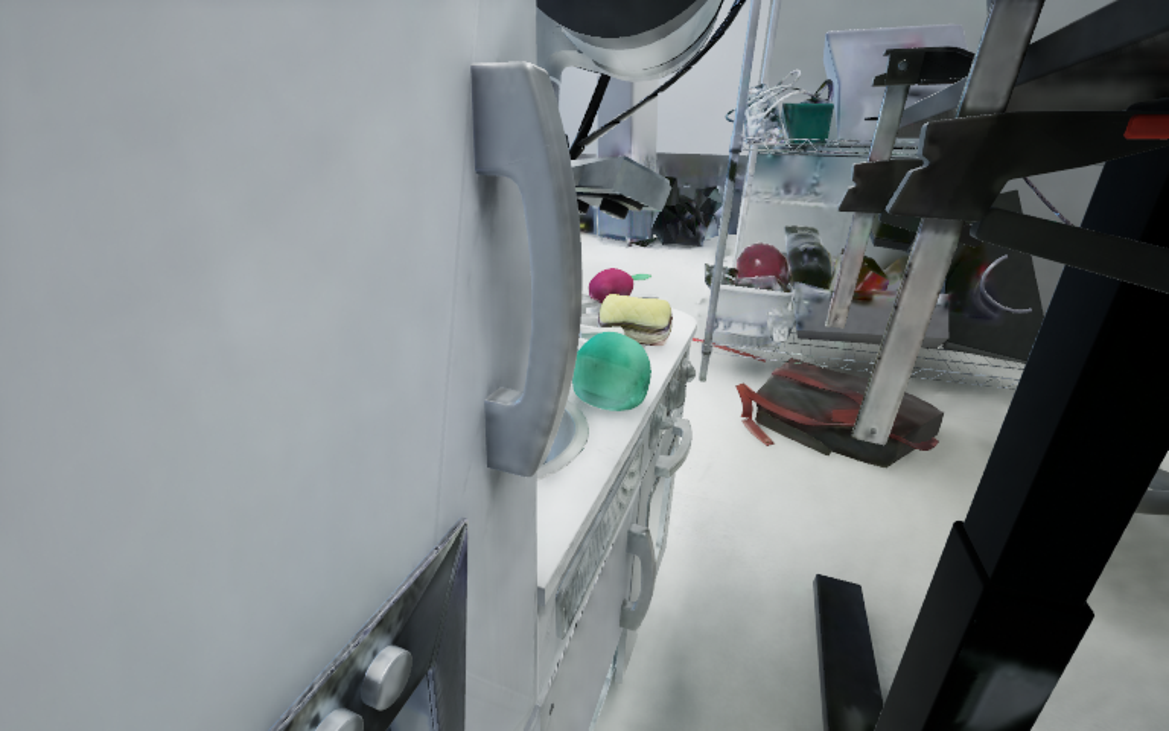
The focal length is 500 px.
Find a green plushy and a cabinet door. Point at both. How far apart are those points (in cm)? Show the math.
Green plushy: at (623, 370), depth ≈ 41.0 cm
Cabinet door: at (595, 638), depth ≈ 41.1 cm
Gap across the image ≈ 22.1 cm
Depth gap = 41.1 - 41.0 = 0.1 cm
Total distance = √(gap across the image² + depth gap²) = √(22.1² + 0.1²) = 22.1 cm
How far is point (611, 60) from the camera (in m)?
0.258
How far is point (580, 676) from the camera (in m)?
0.379
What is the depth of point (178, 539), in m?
0.080
